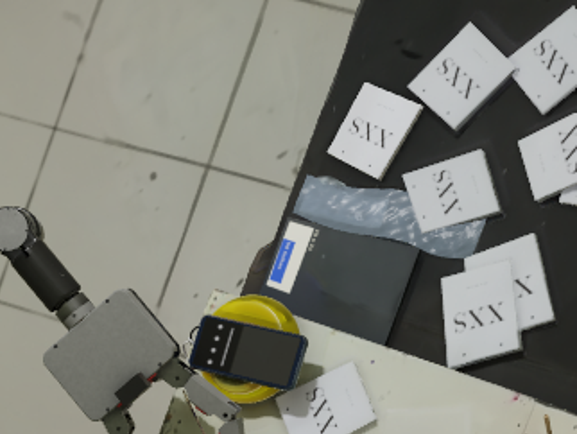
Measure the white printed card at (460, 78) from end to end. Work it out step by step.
Actual span ≈ 11.4 cm
Endpoints: (432, 108), (494, 45)
Span in the image = √((494 − 432)² + (108 − 45)²) = 88 px
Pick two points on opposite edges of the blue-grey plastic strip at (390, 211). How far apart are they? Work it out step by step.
Actual span ≈ 6.5 cm
Endpoints: (384, 236), (396, 190)
Span in the image = √((396 − 384)² + (236 − 190)²) = 48 px
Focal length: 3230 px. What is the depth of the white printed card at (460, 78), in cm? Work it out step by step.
Depth = focal length × actual span / span in the image = 3230 × 11.4 / 88 = 418.4 cm
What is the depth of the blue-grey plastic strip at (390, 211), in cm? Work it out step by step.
Depth = focal length × actual span / span in the image = 3230 × 6.5 / 48 = 437.4 cm
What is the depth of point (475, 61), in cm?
421.1
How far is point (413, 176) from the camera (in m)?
4.215
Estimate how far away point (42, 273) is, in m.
4.115
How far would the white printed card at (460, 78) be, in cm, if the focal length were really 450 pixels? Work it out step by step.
Depth = focal length × actual span / span in the image = 450 × 11.4 / 88 = 58.3 cm
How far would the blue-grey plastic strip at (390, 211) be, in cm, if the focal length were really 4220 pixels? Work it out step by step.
Depth = focal length × actual span / span in the image = 4220 × 6.5 / 48 = 571.5 cm
